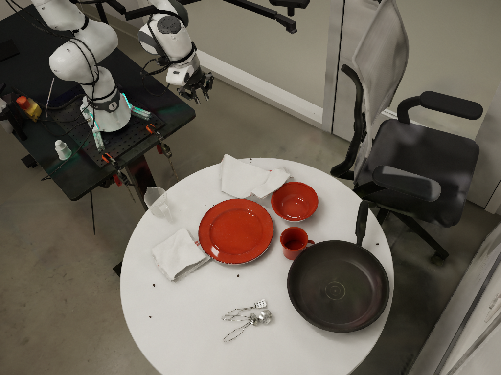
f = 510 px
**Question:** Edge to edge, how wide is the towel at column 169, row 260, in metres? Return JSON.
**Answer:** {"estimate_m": 0.16}

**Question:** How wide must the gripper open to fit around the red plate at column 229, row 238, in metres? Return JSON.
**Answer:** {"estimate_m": 0.26}

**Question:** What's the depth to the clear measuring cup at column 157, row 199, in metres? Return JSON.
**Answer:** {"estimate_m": 1.88}

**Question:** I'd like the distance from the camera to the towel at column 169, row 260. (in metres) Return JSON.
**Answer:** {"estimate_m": 1.73}

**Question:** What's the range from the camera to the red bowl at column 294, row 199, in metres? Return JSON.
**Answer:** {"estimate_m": 1.86}

